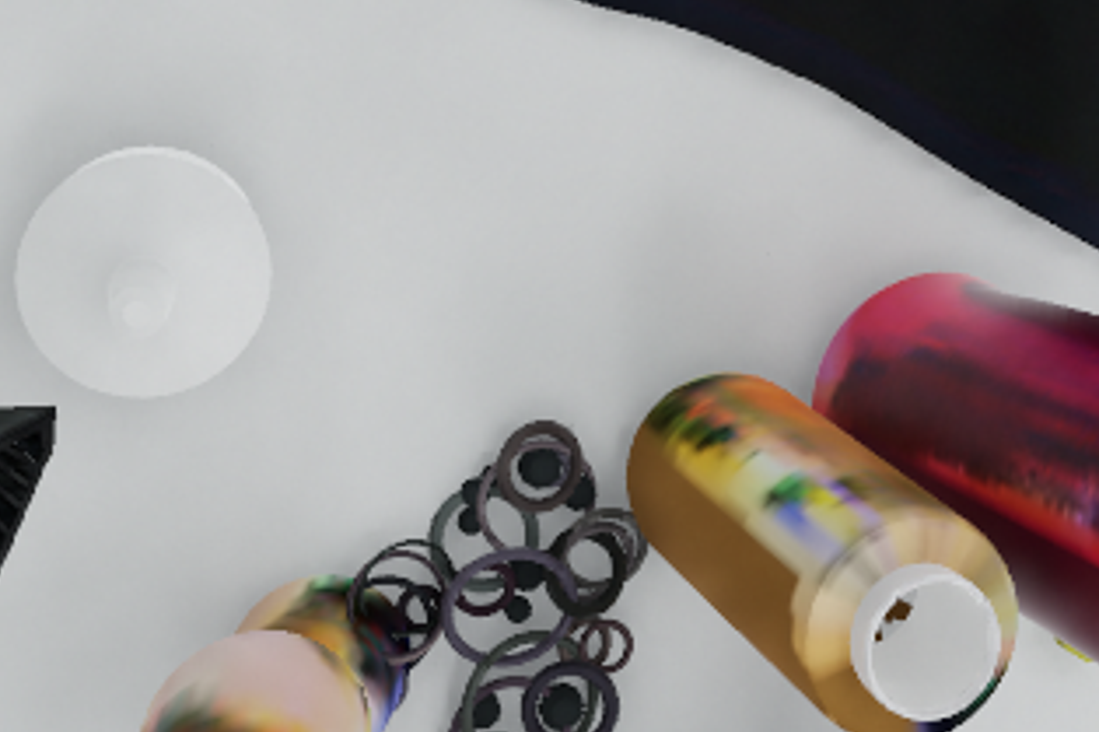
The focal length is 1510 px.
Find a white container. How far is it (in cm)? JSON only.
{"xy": [106, 274], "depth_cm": 28.6}
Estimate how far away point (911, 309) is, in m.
0.368
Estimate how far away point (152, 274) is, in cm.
27.2
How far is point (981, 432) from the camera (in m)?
0.309
